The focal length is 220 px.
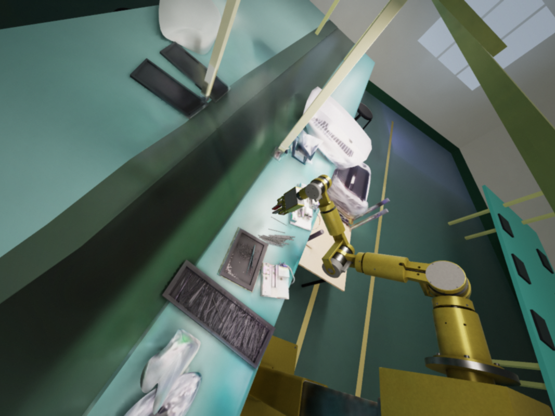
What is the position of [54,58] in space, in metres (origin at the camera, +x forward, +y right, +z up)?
(0.977, -1.090, 0.725)

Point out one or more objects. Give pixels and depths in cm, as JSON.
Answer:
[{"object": "small dark grey tray", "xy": [241, 282], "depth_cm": 98.7}, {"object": "long dark grey tray", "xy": [187, 263], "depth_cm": 89.2}, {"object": "pale yellow post", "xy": [384, 21], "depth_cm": 90.9}, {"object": "white plastic bag", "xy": [347, 145], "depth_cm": 176.1}]

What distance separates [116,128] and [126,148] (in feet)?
0.398

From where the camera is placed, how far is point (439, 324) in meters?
0.654

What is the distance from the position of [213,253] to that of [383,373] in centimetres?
73.5

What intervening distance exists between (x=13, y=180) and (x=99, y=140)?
12.94 inches

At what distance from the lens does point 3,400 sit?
51.9 centimetres

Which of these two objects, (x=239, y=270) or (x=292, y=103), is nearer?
(x=239, y=270)

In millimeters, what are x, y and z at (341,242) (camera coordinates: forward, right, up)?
(914, 247, -140)

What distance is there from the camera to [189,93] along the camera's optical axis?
52.65 inches

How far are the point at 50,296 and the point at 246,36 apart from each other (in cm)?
237.5

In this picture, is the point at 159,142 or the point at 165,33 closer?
the point at 159,142

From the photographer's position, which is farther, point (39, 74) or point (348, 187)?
point (348, 187)

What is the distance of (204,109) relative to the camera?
4.427 ft

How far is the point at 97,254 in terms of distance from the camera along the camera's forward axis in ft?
2.476

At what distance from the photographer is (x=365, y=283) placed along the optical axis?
2.555 meters

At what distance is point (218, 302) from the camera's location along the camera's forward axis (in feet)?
2.956

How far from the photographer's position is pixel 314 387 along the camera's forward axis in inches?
34.33
